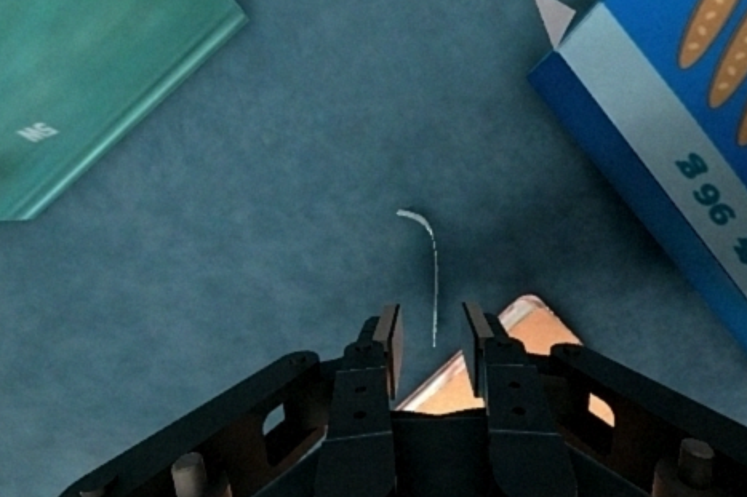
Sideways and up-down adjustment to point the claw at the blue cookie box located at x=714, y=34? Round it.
4 inches to the right / 4 inches up
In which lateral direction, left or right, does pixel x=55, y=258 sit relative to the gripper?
Left
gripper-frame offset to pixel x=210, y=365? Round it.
5 inches to the left / 2 inches down / 2 inches forward
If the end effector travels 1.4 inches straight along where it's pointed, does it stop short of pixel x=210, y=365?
Yes
